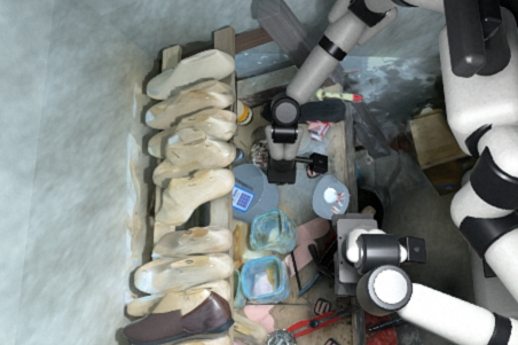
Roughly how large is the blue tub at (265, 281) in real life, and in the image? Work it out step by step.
Actual size ≈ 11.8 cm
Edges: (241, 285), (288, 276)
Apparent size = √((288 − 241)² + (285 − 276)²) = 48 px
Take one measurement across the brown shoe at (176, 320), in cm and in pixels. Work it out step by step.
Actual size ≈ 10.0 cm
Edges: (171, 292), (180, 339)
Apparent size = √((180 − 171)² + (339 − 292)²) = 48 px
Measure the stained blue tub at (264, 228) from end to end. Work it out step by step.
Actual size ≈ 11.9 cm
Edges: (250, 230), (296, 230)
Apparent size = 296 − 250 = 46 px
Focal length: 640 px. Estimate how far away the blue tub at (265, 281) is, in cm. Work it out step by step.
Depth = focal length × actual size / apparent size = 640 × 11.8 / 48 = 157.3 cm
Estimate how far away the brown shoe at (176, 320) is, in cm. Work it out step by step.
Depth = focal length × actual size / apparent size = 640 × 10.0 / 48 = 133.3 cm
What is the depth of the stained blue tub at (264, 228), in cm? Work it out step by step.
Depth = focal length × actual size / apparent size = 640 × 11.9 / 46 = 165.6 cm
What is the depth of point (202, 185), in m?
1.398
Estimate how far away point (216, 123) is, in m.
1.435
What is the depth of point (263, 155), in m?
1.727
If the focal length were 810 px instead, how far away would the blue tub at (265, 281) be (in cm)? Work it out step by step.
Depth = focal length × actual size / apparent size = 810 × 11.8 / 48 = 199.1 cm
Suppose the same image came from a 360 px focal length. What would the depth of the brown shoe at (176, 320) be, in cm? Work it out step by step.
Depth = focal length × actual size / apparent size = 360 × 10.0 / 48 = 75.0 cm
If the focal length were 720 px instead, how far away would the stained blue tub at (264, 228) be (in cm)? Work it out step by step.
Depth = focal length × actual size / apparent size = 720 × 11.9 / 46 = 186.3 cm
